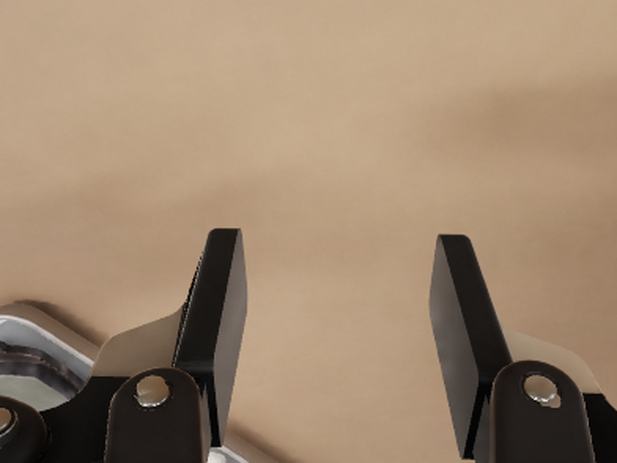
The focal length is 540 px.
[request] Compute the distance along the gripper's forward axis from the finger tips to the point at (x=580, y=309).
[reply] 8.8cm.
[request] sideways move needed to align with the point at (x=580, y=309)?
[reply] 11.1cm right.
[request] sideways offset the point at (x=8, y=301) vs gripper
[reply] 14.8cm left.
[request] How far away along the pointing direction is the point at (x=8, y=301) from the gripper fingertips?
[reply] 9.4cm.
